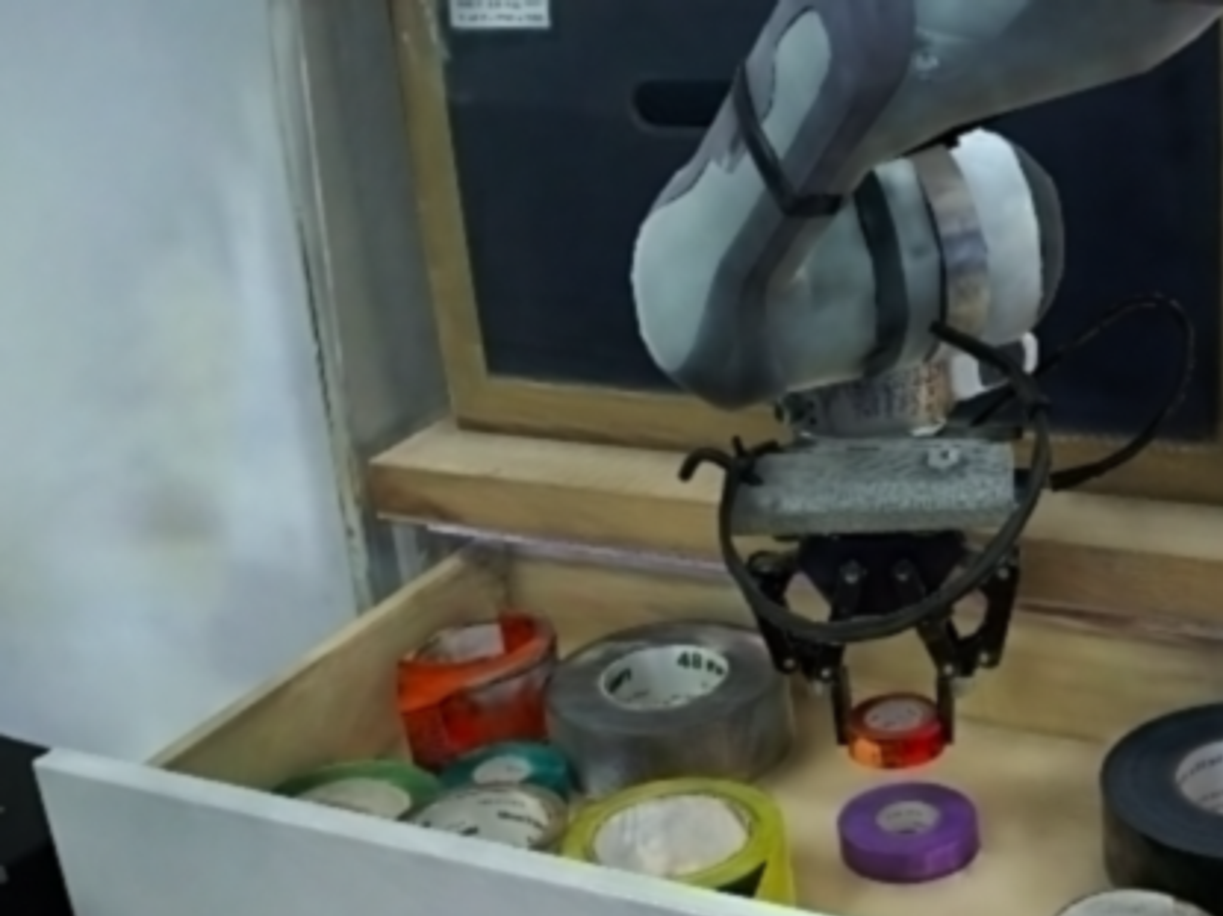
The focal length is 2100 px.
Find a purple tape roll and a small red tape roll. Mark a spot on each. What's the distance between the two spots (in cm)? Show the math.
Purple tape roll: pixel (953, 820), depth ≈ 109.2 cm
Small red tape roll: pixel (897, 714), depth ≈ 108.9 cm
Gap across the image ≈ 6.3 cm
Depth gap = 109.2 - 108.9 = 0.3 cm
Straight-line distance = sqrt(gap across the image^2 + depth gap^2) = sqrt(6.3^2 + 0.3^2) = 6.3 cm
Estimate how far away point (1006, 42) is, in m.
0.674
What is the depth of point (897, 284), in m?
0.839
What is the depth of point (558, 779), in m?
1.175
